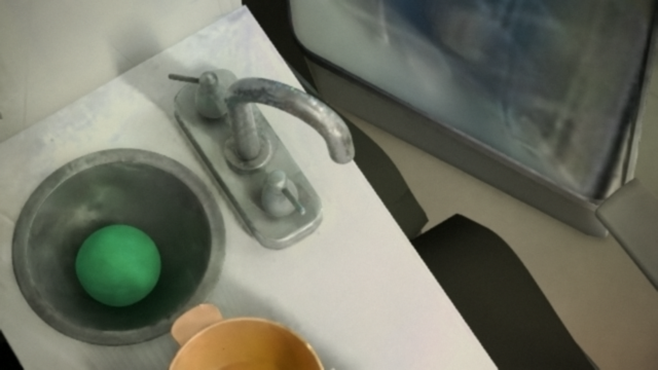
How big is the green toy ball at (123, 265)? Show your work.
Actual span ≈ 6.5 cm
Endpoints: (76, 265), (160, 265)
Span in pixels = 160 − 76 = 84 px
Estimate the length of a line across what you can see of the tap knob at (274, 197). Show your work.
Actual span ≈ 2.8 cm
Endpoints: (262, 203), (296, 189)
Span in pixels = √((296 − 262)² + (203 − 189)²) = 37 px
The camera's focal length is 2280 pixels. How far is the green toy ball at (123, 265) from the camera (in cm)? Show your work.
Depth = focal length × actual span ÷ span in pixels = 2280 × 6.5 ÷ 84 = 176.4 cm
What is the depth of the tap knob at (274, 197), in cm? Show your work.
Depth = focal length × actual span ÷ span in pixels = 2280 × 2.8 ÷ 37 = 172.5 cm
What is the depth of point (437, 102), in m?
2.61
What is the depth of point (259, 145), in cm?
176.4
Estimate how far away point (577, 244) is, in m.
2.68
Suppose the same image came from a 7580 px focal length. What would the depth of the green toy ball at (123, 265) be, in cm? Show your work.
Depth = focal length × actual span ÷ span in pixels = 7580 × 6.5 ÷ 84 = 586.5 cm
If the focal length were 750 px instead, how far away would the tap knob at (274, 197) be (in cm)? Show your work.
Depth = focal length × actual span ÷ span in pixels = 750 × 2.8 ÷ 37 = 56.8 cm
